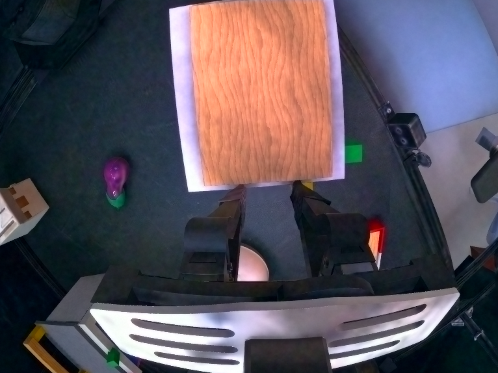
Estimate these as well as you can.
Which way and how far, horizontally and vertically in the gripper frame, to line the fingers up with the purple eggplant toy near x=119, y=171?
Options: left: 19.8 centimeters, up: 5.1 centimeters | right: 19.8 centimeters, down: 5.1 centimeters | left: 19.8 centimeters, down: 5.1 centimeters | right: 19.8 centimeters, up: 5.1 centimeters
left: 19.8 centimeters, down: 5.1 centimeters
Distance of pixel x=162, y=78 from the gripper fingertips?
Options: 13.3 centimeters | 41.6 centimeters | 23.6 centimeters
23.6 centimeters
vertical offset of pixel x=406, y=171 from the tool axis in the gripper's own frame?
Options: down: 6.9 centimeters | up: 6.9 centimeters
down: 6.9 centimeters
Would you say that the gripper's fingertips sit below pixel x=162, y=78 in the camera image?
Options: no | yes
yes
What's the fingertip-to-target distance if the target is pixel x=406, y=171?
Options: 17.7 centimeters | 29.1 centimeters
29.1 centimeters
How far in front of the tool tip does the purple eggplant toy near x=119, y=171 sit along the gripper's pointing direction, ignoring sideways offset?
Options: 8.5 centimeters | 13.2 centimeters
13.2 centimeters
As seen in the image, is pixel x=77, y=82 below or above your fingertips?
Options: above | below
above
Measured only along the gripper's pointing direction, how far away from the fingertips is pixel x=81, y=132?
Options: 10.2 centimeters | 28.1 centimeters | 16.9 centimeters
16.9 centimeters
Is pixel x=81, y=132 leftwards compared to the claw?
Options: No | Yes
Yes
